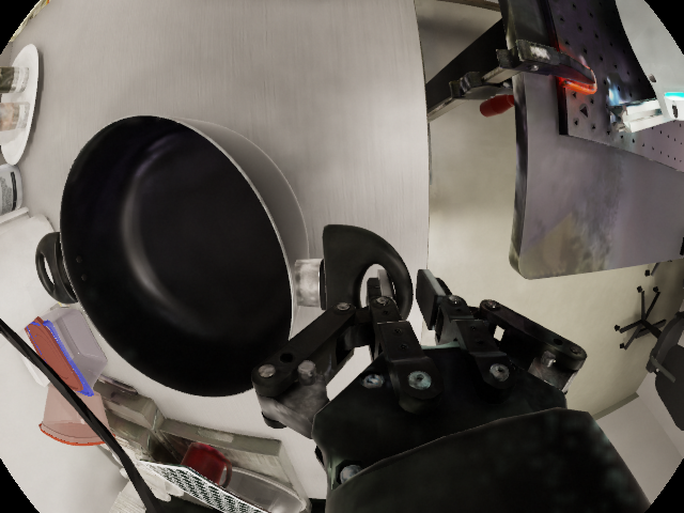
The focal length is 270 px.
Query: Distance of the gray tray at 241,453 relative to the food container at 77,330? Roughly is fine.
Result: approximately 39 cm
Query: The gray tray at 241,453 — depth? Roughly is fine.
Result: approximately 43 cm
Query: Looking at this photo, what's the depth of the food container at 77,330? Roughly is fine.
Result: approximately 30 cm
